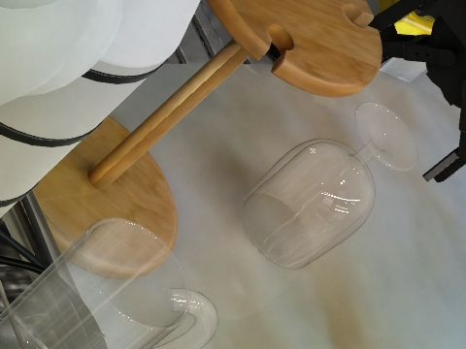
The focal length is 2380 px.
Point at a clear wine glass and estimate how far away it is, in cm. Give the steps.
Position in the image: (305, 229)
Edge pixels: (261, 252), (397, 115)
Size in the image = √((397 - 261)² + (252 - 115)²) = 193 px
Actual size ≈ 15.4 cm
Distance = focal length × actual size / size in the image = 2380 × 15.4 / 193 = 189.9 cm
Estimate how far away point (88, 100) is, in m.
1.214
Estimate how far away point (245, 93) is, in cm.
200.1
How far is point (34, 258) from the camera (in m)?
1.577
